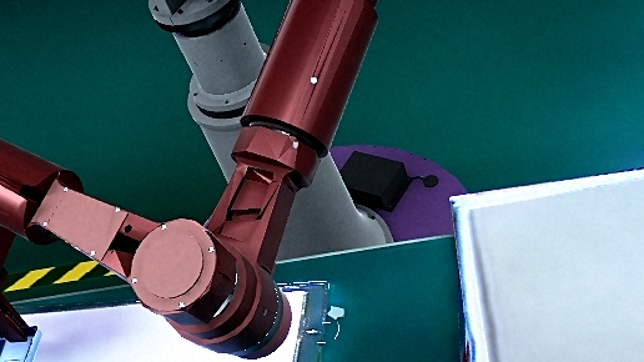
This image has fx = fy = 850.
Distance from camera to pixel (186, 130): does it exceed 600 centimetres? Answer yes or no.
No.
What's the distance between pixel (538, 0) and pixel (436, 283)? [cm]
160.4
How far away from the viewer does pixel (507, 286) sit? [cm]
81.1
In terms of depth, which comes first from the camera: pixel (538, 0) or pixel (204, 24)?
pixel (204, 24)
Report the point-to-point distance between pixel (507, 286) and pixel (204, 24). [cm]
50.0
what's the real distance pixel (131, 307) to pixel (186, 130)
[cm]
144.6
checking depth order, pixel (436, 283) or pixel (547, 51) nearer the camera?
pixel (436, 283)
What depth does the camera see pixel (131, 307) at? [cm]
94.9
